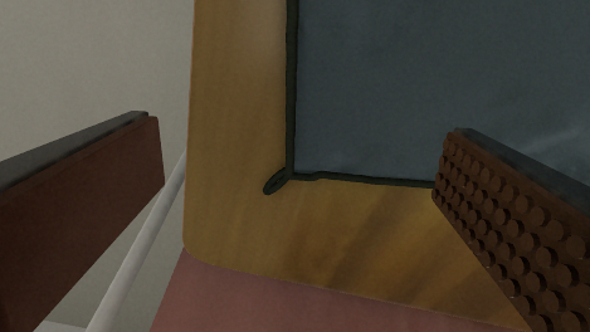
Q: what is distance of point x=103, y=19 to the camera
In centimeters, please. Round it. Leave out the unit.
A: 96
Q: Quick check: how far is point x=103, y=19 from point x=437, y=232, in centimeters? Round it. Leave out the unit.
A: 106
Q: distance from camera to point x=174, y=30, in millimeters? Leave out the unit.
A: 965
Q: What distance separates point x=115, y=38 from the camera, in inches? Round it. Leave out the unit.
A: 39
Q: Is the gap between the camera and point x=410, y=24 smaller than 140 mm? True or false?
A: False
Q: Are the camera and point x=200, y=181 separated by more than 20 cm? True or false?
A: True
